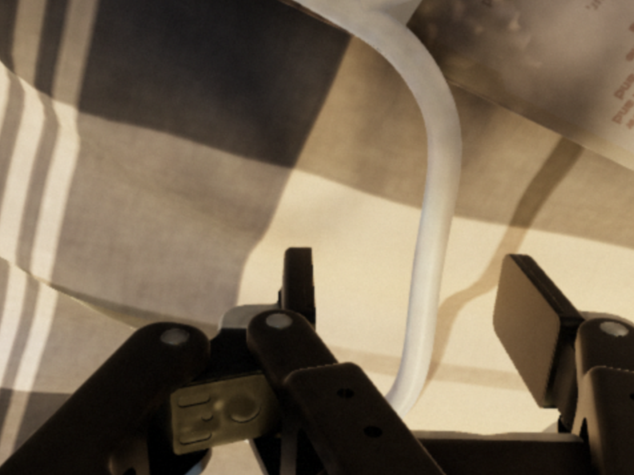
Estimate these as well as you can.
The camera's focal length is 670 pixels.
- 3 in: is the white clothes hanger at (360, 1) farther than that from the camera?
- yep
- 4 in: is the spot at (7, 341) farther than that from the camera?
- yep
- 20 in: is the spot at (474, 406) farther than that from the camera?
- nope
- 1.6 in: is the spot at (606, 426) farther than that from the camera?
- yep
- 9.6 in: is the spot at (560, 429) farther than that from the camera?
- nope
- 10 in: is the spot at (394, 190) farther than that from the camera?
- nope
